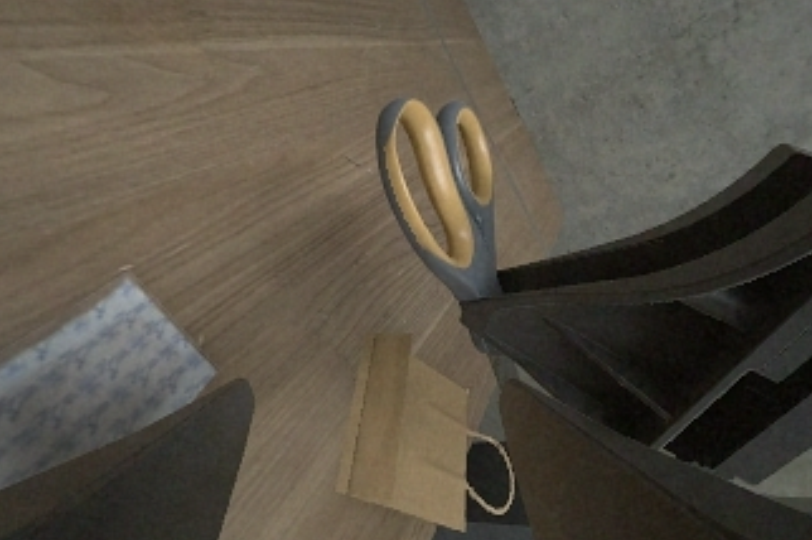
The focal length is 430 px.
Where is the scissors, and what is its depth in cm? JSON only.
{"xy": [424, 132], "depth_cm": 16.5}
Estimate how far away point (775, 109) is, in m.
0.684
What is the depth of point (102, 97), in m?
0.235
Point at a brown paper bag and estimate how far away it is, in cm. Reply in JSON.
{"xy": [389, 399], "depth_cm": 30.1}
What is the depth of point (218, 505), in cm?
9.0
